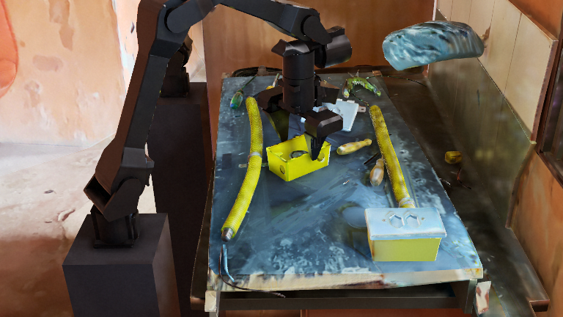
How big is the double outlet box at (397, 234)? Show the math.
Actual size ≈ 11.4 cm
Opposite edges: (368, 234), (446, 234)
Size in the image = 446 - 368 = 78 px
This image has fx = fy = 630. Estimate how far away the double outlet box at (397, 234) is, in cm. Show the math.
Distance = focal length · actual size / size in the image = 630 · 11.4 / 78 = 92.1 cm
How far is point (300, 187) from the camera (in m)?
1.148
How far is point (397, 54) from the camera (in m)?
1.253
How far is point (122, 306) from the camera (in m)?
1.007
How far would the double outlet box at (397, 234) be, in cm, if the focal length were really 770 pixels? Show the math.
Distance = focal length · actual size / size in the image = 770 · 11.4 / 78 = 112.5 cm
